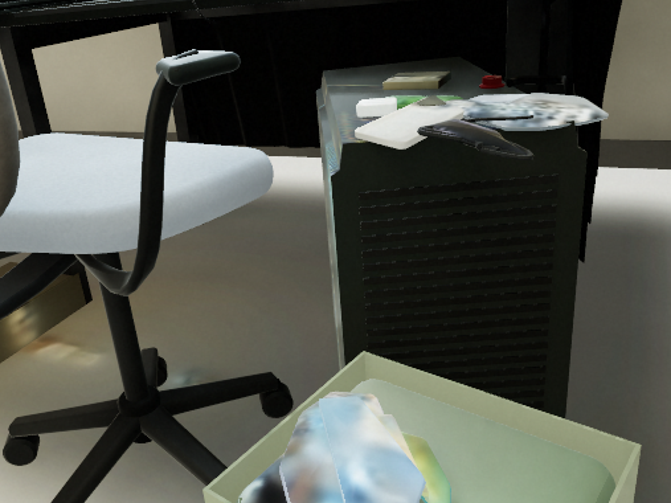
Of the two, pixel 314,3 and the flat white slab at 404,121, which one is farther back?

pixel 314,3

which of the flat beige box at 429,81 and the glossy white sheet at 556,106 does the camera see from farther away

the flat beige box

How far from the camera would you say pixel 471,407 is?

720mm

